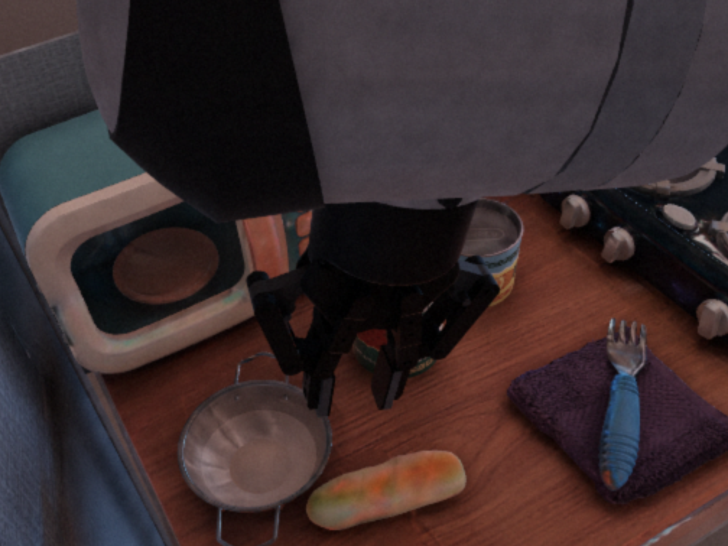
Query: How wide does the hand have to open to take the bread at (x=438, y=473)?
Result: approx. 1.2 inches
Query: depth of the fork at (x=626, y=402)
Result: approx. 18.3 inches
Query: How long is the bread at (x=438, y=473), measured along its longest visible side?
Result: approx. 3.9 inches
